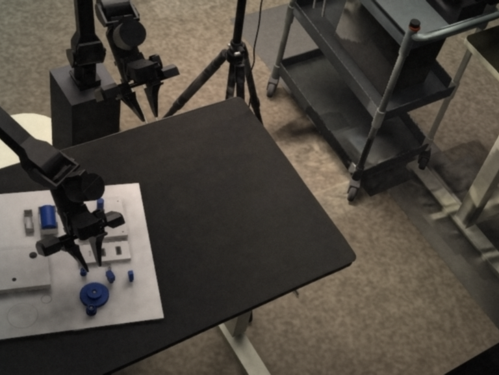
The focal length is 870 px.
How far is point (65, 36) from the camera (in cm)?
349.9
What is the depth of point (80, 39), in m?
2.19
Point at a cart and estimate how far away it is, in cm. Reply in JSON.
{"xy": [394, 138], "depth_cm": 343.2}
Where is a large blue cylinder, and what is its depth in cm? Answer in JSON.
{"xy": [49, 222], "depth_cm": 199.2}
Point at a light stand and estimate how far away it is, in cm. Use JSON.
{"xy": [239, 69], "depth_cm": 237.3}
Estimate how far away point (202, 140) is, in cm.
229.4
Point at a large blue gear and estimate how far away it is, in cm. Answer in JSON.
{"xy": [84, 296], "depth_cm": 192.2}
